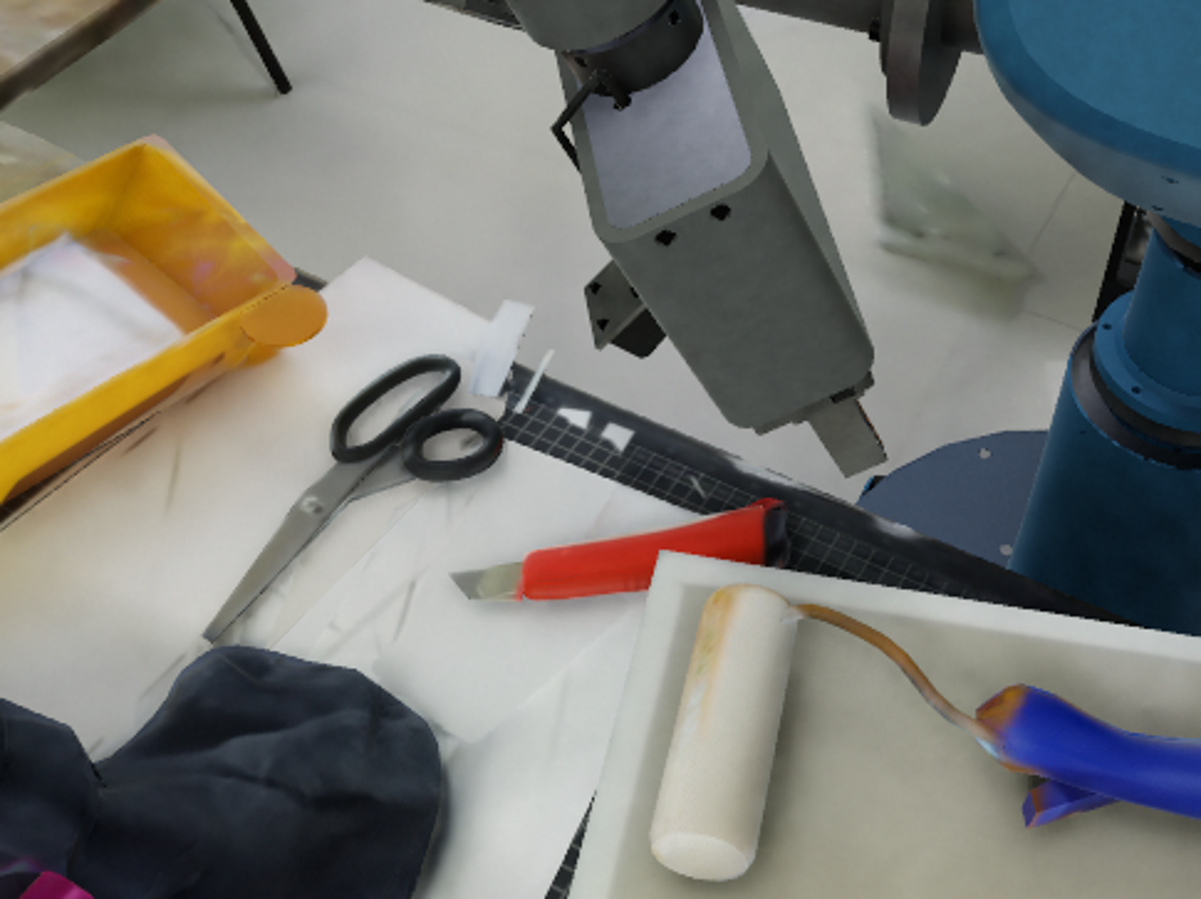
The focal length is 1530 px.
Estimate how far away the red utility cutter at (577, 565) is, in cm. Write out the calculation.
True span ≈ 16.4 cm
Opposite edges: (458, 585), (789, 531)
Span in pixels = sqrt((789 - 458)^2 + (585 - 531)^2) = 335 px
Depth = focal length * true span / span in pixels = 1530 * 16.4 / 335 = 74.9 cm
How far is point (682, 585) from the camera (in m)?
0.625
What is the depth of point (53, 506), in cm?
77.2
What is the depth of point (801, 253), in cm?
38.2
